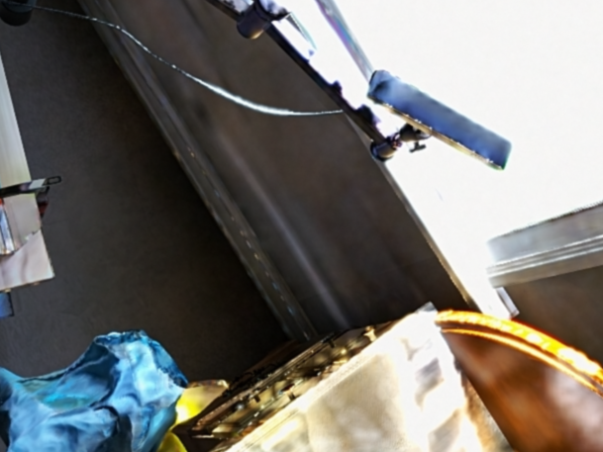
Let me know the depth of the spot at <257, 365>. No need to be exact. -> about 2.2m
Compare the spot at <232, 426> with the spot at <40, 443>: which one is closer to the camera? -> the spot at <40, 443>
The spot at <448, 349> or the blue cloth at pixel <52, 446>: which one is nearer the camera? -> the blue cloth at pixel <52, 446>
What's the camera depth reading for the spot at <92, 404>? No need to be exact. -> about 1.3m
I'd like the distance from the camera to the spot at <10, 439>. No need to be exact. -> about 1.3m
camera to the spot at <35, 397> distance pls
No need to be exact. -> about 1.3m
